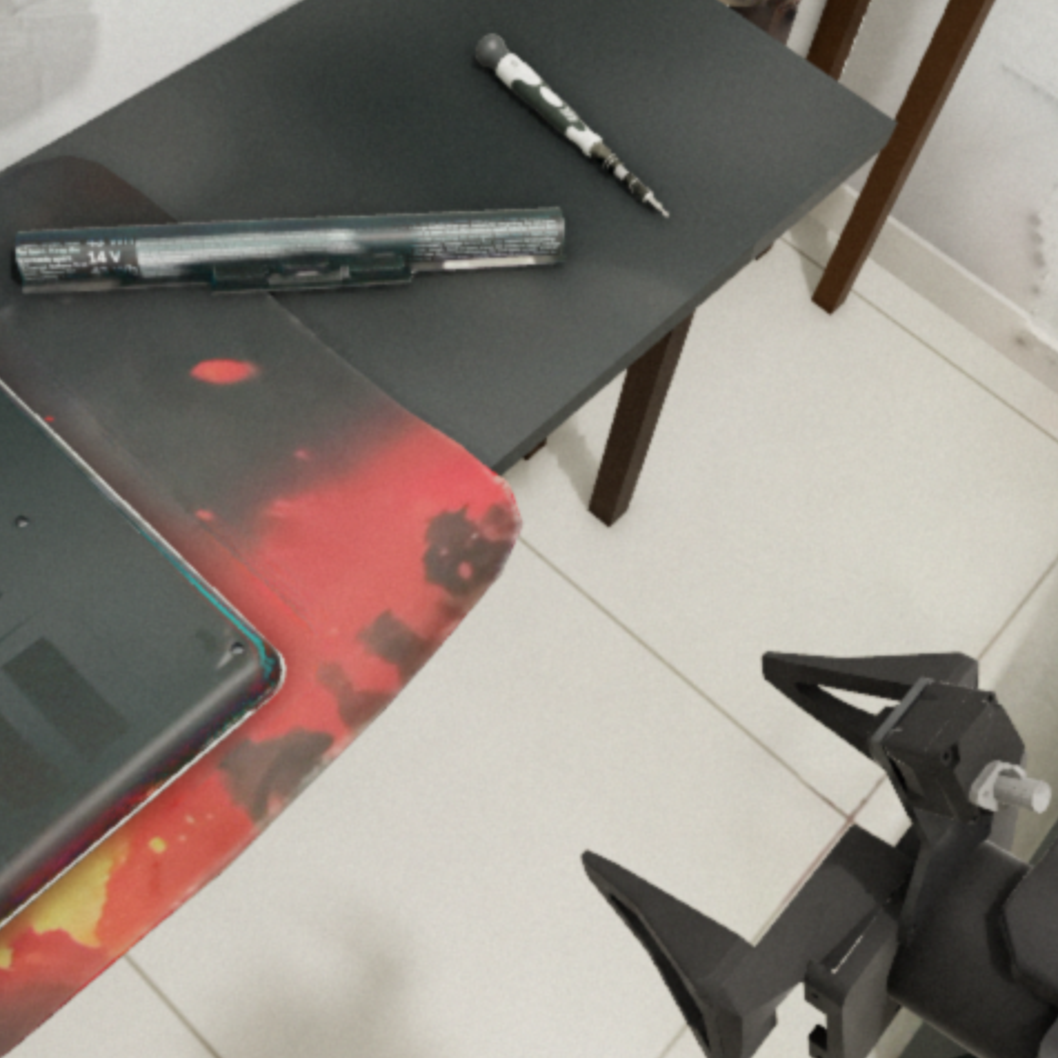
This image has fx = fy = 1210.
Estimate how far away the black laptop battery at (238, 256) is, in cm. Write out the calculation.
True size ≈ 27.3 cm
Edge pixels: (18, 265), (564, 243)
Size in the image = √((564 - 18)² + (265 - 243)²) = 546 px
Depth = focal length · true size / size in the image = 1210 · 27.3 / 546 = 60.5 cm
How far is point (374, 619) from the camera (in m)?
0.539
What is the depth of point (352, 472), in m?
0.572
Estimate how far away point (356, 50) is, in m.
0.709
